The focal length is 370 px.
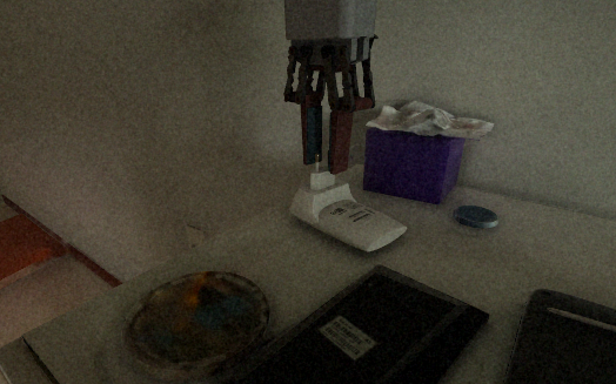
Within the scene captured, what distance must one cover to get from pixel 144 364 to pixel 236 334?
58 millimetres

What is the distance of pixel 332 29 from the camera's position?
0.31 metres

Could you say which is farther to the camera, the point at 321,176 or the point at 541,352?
the point at 321,176

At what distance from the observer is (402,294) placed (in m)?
0.26

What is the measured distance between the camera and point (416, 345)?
0.22 meters

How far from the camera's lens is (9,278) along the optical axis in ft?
4.74

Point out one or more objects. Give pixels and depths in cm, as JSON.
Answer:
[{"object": "white plug charger", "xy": [327, 206], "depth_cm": 38.3}, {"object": "purple box", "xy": [406, 155], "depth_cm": 44.0}, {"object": "blue disc", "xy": [460, 214], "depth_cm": 40.4}, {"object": "crumpled white wrapping", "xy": [446, 126], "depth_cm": 41.7}, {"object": "round coaster", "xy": [226, 304], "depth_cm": 26.2}]

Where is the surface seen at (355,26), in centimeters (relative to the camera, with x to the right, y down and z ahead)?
(3.7, -13.2, 30.3)

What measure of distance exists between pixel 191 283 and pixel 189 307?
0.03 meters

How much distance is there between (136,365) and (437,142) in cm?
35.9

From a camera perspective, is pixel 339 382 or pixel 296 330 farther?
pixel 296 330

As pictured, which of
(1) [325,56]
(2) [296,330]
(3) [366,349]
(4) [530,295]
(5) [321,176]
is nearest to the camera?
(3) [366,349]

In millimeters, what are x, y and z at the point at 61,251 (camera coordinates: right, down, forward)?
(-1156, 281, 1642)

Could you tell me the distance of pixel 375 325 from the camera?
22.9 centimetres

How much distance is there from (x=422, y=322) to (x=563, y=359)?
72 mm

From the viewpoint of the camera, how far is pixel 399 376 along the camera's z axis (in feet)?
0.69

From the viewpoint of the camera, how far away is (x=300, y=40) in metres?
0.35

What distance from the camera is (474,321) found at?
25.4 cm
